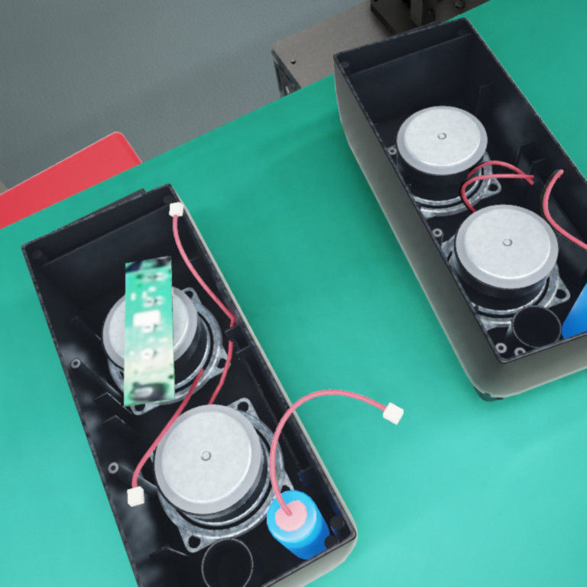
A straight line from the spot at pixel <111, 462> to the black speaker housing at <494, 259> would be 22 centimeters long.
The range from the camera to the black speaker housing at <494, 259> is 34 centimeters.
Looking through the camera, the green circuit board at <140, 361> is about 33 centimeters away.
